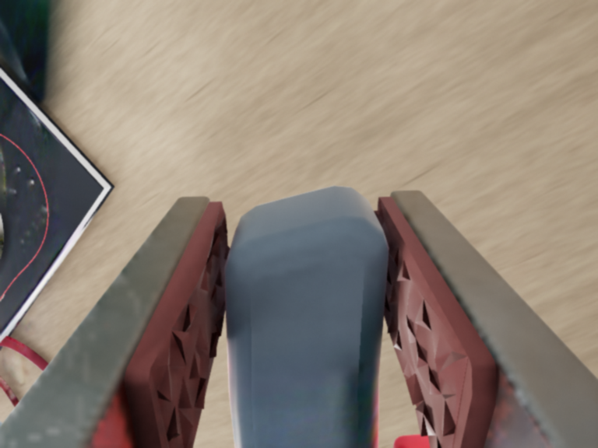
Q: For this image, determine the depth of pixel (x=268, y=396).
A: 6.2 cm
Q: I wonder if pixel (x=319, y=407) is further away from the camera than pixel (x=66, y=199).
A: No
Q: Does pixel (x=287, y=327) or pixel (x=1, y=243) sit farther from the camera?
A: Pixel (x=1, y=243)
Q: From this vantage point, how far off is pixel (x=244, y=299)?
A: 5.5 cm
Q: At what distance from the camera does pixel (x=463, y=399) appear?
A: 3.6 cm
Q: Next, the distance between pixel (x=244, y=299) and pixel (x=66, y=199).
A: 25.8 cm
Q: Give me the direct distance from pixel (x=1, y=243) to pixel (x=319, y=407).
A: 31.3 cm
